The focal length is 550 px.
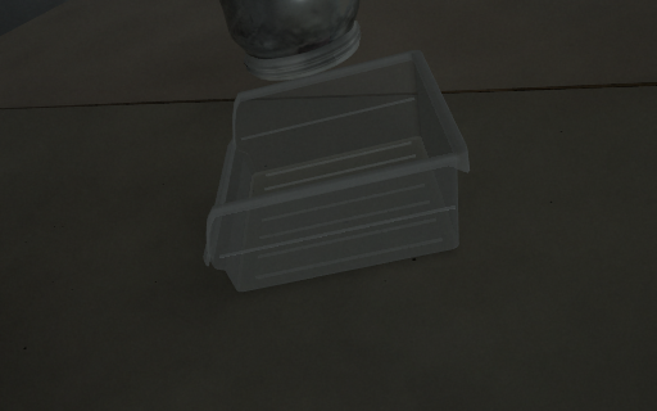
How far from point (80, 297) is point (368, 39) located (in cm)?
27.0

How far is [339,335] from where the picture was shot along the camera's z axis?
19.3 cm

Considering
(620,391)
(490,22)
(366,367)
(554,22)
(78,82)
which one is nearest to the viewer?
(620,391)

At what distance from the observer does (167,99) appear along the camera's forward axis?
1.336 feet

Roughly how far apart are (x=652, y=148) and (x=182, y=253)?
0.687 feet

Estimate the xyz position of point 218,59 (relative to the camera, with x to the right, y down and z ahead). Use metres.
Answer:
(-0.090, -0.119, 0.451)

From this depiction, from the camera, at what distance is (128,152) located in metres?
0.354

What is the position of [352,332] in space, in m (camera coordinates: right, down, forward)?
(0.008, 0.044, 0.193)

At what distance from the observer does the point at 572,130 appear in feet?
0.842

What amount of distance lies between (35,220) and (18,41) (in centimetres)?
48.1

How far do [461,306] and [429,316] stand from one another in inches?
0.46

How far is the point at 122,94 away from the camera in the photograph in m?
0.440

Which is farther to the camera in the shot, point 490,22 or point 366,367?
point 490,22

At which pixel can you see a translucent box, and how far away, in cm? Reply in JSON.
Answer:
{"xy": [358, 204], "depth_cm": 19.5}

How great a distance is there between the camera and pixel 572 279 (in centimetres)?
18.8

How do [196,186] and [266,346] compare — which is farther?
[196,186]

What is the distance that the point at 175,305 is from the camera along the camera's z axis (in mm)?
226

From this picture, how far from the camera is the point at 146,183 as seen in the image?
0.315 meters
